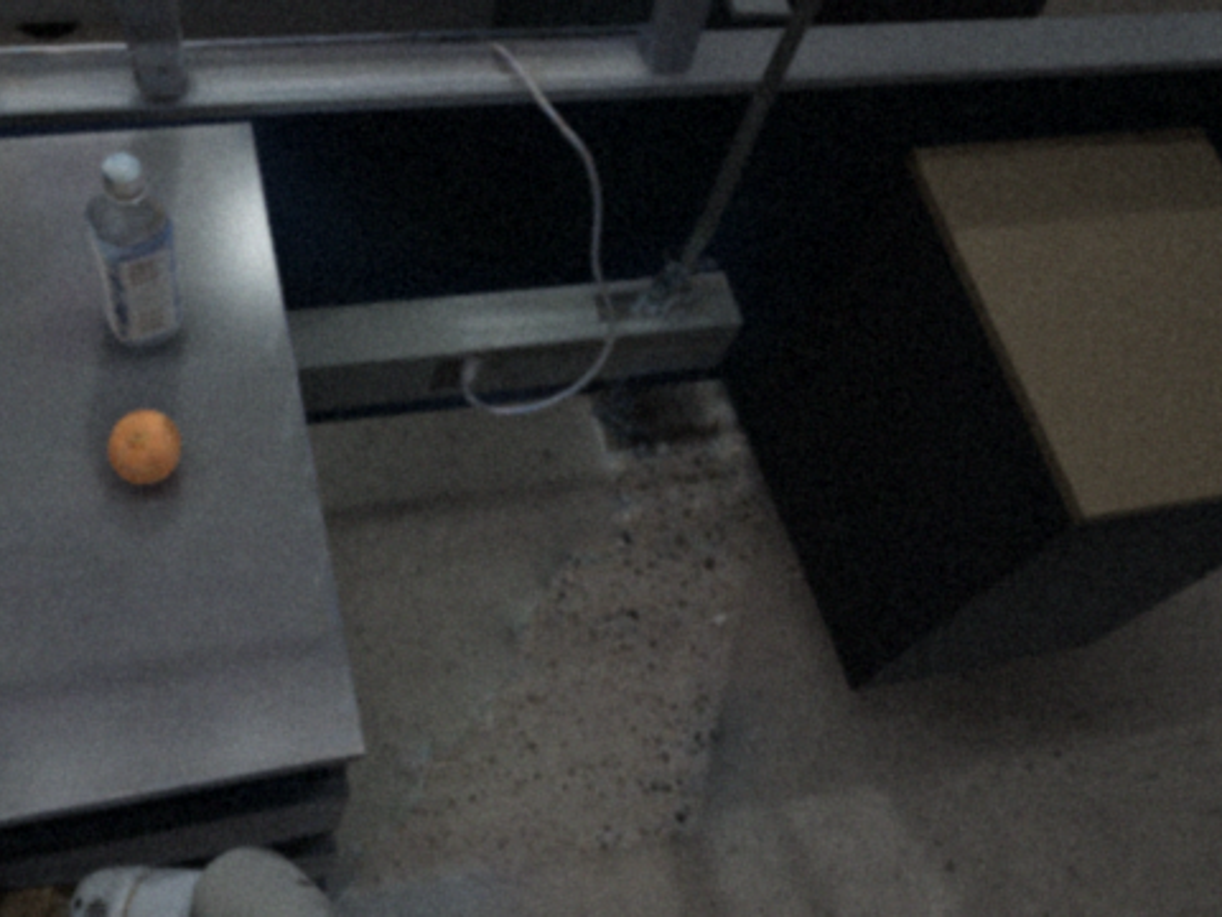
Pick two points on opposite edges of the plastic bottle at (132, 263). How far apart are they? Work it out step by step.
Actual size ≈ 6.1 cm
Opposite edges: (97, 270), (175, 255)
Size in the image = √((175 − 97)² + (270 − 255)²) = 79 px
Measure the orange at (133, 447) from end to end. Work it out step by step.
Actual size ≈ 5.6 cm
Opposite edges: (106, 447), (180, 447)
Size in the image = 180 − 106 = 74 px
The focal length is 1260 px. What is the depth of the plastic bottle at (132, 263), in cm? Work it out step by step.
Distance = focal length × actual size ÷ size in the image = 1260 × 6.1 ÷ 79 = 97.3 cm
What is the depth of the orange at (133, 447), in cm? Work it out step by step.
Distance = focal length × actual size ÷ size in the image = 1260 × 5.6 ÷ 74 = 95.4 cm
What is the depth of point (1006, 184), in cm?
154.8
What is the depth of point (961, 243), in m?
1.490
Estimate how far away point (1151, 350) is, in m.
1.460
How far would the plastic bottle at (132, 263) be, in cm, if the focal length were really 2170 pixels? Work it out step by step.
Distance = focal length × actual size ÷ size in the image = 2170 × 6.1 ÷ 79 = 167.6 cm
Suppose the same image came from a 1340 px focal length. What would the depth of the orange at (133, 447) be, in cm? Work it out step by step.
Distance = focal length × actual size ÷ size in the image = 1340 × 5.6 ÷ 74 = 101.4 cm
